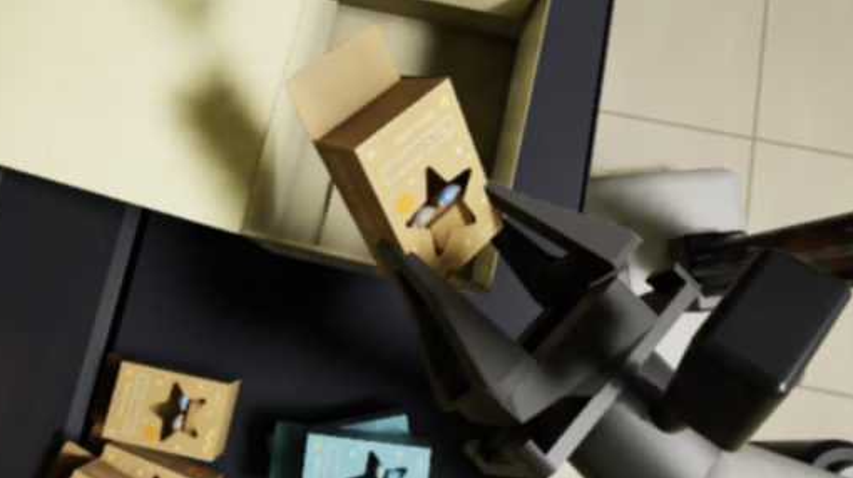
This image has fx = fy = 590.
Q: Which is the closer of the two, the blue small box located at [383, 468] or the tan small box located at [372, 117]?
A: The tan small box.
Q: I want to know how far the blue small box located at [383, 468] is from the tan small box located at [372, 117]. (in millimeters)
A: About 236 mm.
Q: Tell me if the tan small box located at [372, 117] would slide into a 30 mm opening without touching the sides. Answer yes or no.
A: No.
Q: Along its longest axis, how long is the tan small box located at [372, 117] (millimeters)?
A: About 105 mm.
